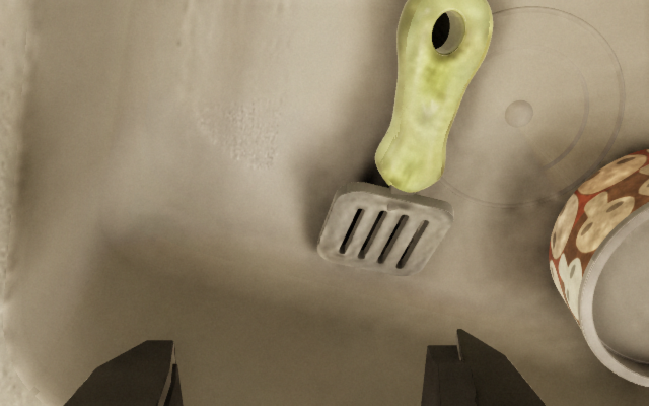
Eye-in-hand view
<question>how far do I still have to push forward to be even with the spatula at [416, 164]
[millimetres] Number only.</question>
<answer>80</answer>
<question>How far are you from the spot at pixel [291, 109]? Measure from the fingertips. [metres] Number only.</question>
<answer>0.102</answer>
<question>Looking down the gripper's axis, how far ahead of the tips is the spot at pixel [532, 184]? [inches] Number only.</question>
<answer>3.9</answer>
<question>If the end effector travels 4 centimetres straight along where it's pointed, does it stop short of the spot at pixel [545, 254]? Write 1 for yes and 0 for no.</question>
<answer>1</answer>
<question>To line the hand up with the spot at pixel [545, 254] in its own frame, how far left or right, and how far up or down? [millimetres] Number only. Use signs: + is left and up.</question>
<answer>-72, -37</answer>
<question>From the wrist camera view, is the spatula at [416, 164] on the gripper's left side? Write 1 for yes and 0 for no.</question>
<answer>0</answer>
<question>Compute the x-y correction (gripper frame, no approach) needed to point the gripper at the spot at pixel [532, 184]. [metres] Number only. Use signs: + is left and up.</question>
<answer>-0.065, -0.013</answer>
